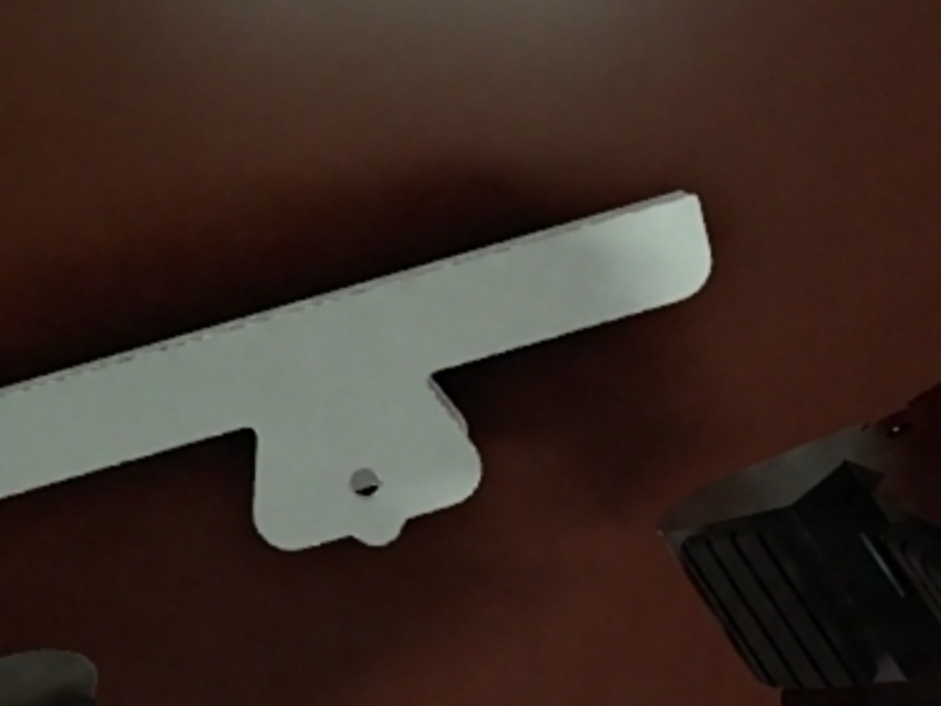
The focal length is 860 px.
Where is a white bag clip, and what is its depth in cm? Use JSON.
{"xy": [344, 409], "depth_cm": 16.3}
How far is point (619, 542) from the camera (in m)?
0.201
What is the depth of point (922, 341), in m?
0.188
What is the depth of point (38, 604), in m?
0.188
